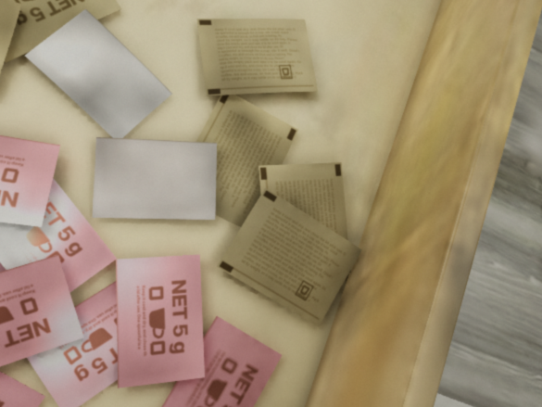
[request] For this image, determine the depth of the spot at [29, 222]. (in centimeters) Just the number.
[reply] 18.7
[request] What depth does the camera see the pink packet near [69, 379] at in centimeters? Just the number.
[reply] 19.0
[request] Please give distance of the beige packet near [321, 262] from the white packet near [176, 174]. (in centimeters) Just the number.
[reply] 8.6
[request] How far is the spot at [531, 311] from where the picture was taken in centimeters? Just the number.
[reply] 108.8
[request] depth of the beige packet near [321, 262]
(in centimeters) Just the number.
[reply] 21.8
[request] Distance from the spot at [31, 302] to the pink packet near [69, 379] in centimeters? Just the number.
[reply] 3.9
